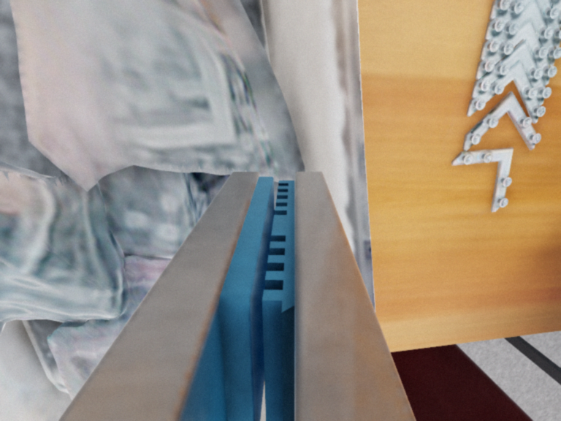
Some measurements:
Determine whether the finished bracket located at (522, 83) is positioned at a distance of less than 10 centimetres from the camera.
Nope
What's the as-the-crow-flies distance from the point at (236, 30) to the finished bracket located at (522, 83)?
17.9 centimetres
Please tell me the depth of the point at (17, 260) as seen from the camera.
12.4 centimetres
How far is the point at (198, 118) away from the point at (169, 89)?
1.4 centimetres
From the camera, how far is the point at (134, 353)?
2.9 centimetres
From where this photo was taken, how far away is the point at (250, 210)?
6.1 centimetres
